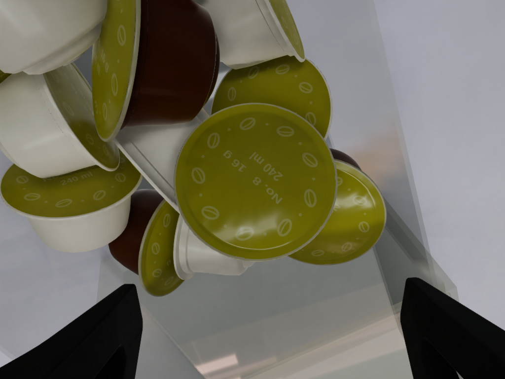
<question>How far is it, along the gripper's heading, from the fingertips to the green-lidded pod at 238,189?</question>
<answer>~4.5cm</answer>
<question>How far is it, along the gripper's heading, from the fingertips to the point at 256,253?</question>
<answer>~3.3cm</answer>
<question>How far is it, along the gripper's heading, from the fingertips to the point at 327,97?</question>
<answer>~9.2cm</answer>
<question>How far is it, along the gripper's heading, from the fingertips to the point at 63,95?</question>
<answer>~7.0cm</answer>
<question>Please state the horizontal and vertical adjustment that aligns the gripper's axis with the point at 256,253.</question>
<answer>0.4cm left / 1.0cm down</answer>
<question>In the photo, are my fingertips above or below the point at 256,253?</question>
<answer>below</answer>
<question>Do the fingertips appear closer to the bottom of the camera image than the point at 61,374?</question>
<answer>no</answer>
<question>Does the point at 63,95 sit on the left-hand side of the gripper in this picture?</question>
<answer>yes</answer>
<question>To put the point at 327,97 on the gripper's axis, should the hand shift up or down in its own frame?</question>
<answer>up</answer>
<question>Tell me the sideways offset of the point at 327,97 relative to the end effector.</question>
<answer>2.5cm right</answer>
